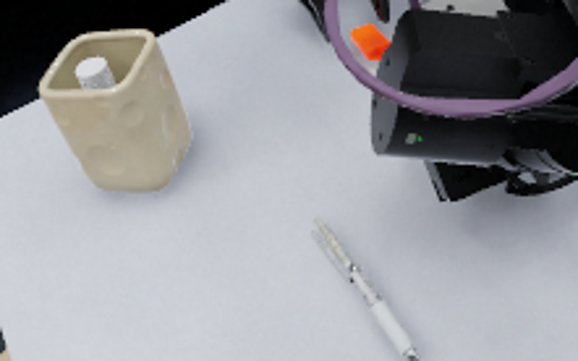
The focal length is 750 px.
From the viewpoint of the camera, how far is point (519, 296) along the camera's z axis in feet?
1.554

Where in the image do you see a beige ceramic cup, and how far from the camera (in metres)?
(139, 145), 0.573 metres

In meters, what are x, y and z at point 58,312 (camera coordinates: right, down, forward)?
(-0.170, 0.098, 0.542)

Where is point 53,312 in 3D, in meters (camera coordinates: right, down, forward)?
(-0.174, 0.098, 0.543)

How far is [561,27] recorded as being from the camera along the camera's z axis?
0.376 meters

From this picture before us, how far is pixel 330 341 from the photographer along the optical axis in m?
0.477

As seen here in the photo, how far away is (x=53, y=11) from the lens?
5.148 ft

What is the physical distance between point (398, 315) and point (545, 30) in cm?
20.1

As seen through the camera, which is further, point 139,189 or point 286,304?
point 139,189

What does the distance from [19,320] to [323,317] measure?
0.751ft

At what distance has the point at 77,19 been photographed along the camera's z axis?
1.610 m

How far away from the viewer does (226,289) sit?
526mm

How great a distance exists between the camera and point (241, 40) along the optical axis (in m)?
0.753

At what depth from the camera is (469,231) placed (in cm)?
52.0

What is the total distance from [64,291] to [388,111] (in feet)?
1.013

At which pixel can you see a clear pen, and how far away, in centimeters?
(320, 236), 53.4 centimeters

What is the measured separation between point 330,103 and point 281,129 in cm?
5.0
